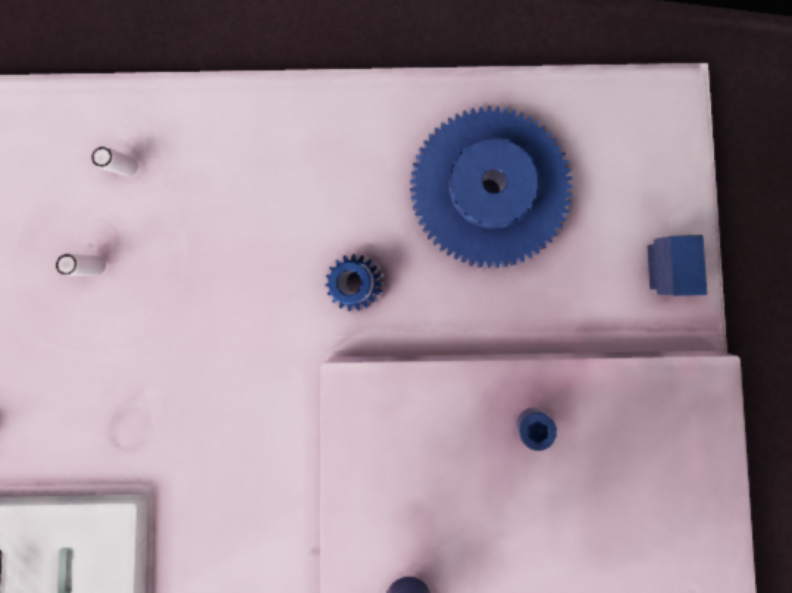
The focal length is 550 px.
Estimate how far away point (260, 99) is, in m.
0.22
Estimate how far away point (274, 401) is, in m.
0.21
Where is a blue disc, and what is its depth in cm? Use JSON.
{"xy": [526, 179], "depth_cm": 19.6}
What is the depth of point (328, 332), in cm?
21.1
